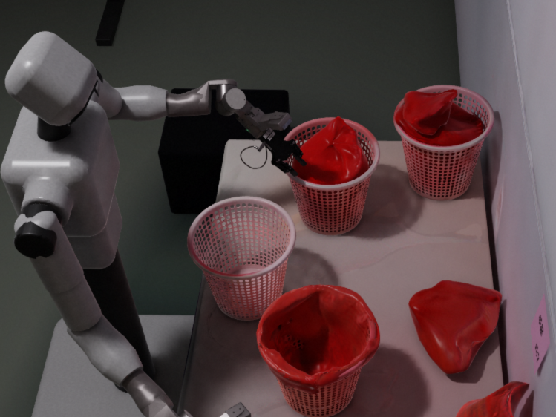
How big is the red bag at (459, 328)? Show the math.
True span ≈ 22.0 cm
Opposite edges: (411, 317), (489, 335)
Span in pixels = √((489 - 411)² + (335 - 317)²) = 80 px
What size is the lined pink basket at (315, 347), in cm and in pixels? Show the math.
True span ≈ 32.6 cm
Opposite edges: (293, 290), (351, 398)
Span in pixels = √((351 - 293)² + (398 - 290)²) = 123 px
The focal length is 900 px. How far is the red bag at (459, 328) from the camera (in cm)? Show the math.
Distance = focal length × true span / span in pixels = 900 × 22.0 / 80 = 247.5 cm
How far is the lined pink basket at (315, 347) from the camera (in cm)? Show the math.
Distance = focal length × true span / span in pixels = 900 × 32.6 / 123 = 238.5 cm
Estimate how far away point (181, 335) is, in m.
2.83
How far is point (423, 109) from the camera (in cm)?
262.9
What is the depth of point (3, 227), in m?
3.46
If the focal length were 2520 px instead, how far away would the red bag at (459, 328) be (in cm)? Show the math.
Distance = focal length × true span / span in pixels = 2520 × 22.0 / 80 = 693.0 cm
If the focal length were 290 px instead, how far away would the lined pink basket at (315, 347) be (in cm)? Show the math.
Distance = focal length × true span / span in pixels = 290 × 32.6 / 123 = 76.9 cm
